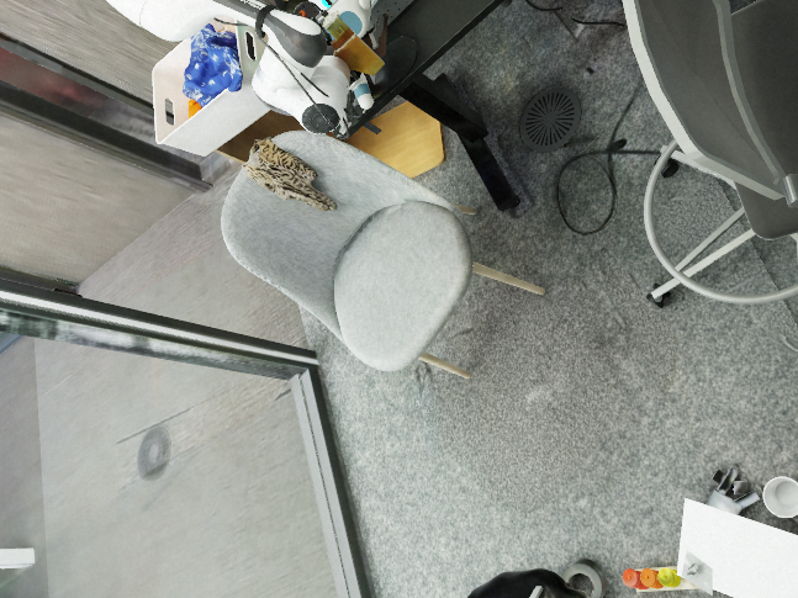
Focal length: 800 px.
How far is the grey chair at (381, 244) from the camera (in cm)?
228.2
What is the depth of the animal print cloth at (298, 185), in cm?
207.1
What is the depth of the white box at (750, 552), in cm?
185.3
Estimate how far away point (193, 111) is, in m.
2.434
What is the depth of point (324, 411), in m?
2.776
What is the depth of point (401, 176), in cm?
215.7
